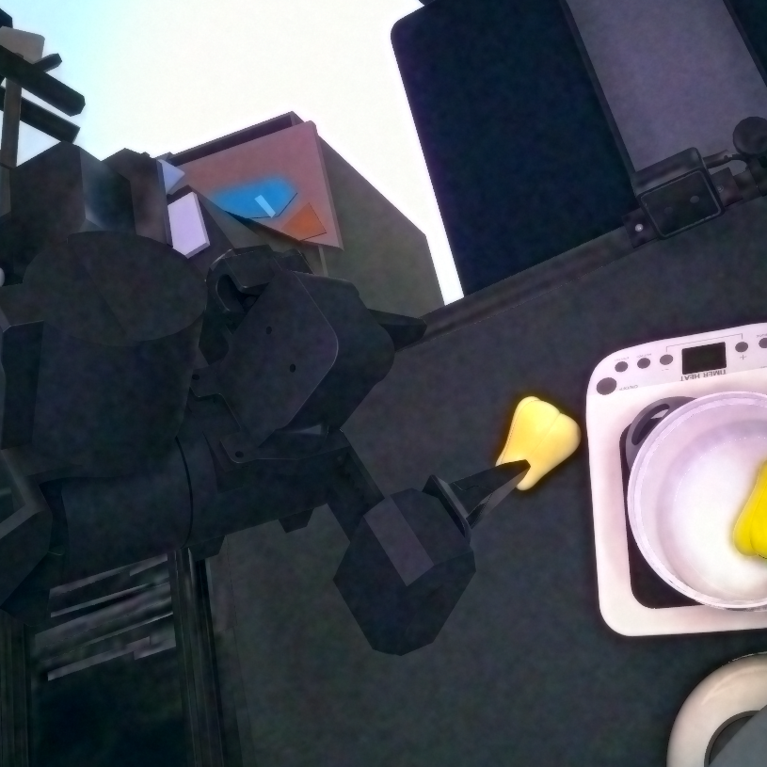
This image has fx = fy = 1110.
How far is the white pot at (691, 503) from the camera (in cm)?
60.0
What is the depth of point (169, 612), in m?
0.83
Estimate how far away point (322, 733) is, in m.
0.74
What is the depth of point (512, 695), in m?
0.69
